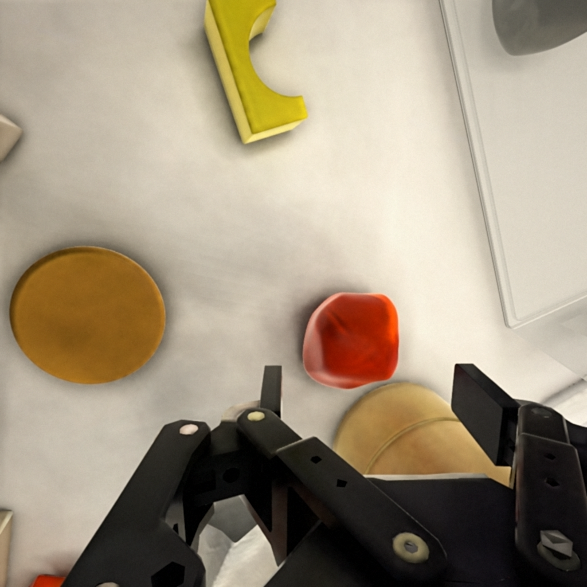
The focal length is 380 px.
the round disc near (x=113, y=307) depth from viewpoint (inches) = 7.9
farther from lens, point (x=259, y=215) or the yellow arch block near (x=233, y=57) = point (x=259, y=215)
range the round disc near (x=113, y=307) to the yellow arch block near (x=233, y=57) (inches) = 5.3
camera-to-point (x=309, y=109) distance (inches) = 8.6
more distant of point (x=172, y=356) / point (x=122, y=81) = point (x=172, y=356)
